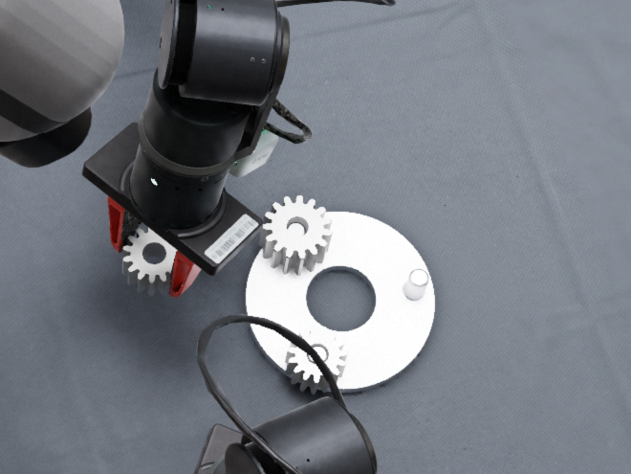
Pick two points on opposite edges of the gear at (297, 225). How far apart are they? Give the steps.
Actual span ≈ 5.4 cm
Opposite edges: (288, 272), (303, 200)
Span in the image = √((303 - 288)² + (272 - 200)²) = 74 px
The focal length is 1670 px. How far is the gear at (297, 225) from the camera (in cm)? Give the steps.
Depth = focal length · actual span / span in the image = 1670 · 5.4 / 74 = 121.9 cm
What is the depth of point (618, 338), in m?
1.24
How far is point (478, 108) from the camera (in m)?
1.30
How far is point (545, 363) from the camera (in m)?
1.23
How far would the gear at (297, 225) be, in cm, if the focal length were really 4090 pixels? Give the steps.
Depth = focal length · actual span / span in the image = 4090 · 5.4 / 74 = 298.5 cm
